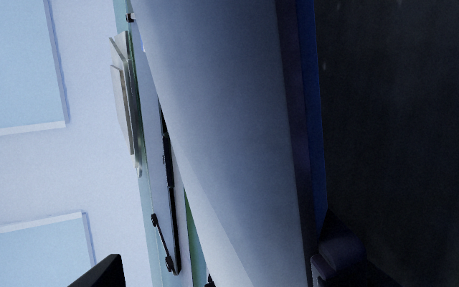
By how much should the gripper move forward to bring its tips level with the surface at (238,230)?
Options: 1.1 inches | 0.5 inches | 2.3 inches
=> 0.5 inches
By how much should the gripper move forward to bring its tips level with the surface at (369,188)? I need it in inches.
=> 0.7 inches.
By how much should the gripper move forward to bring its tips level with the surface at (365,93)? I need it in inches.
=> 1.0 inches.
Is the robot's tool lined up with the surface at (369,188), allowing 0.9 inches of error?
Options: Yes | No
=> No
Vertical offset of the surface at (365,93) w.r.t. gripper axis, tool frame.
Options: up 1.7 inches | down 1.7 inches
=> up 1.7 inches
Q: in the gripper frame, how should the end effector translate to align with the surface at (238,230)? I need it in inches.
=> Right 0.1 inches; up 0.1 inches.
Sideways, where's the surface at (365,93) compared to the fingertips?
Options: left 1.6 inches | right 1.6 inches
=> right 1.6 inches
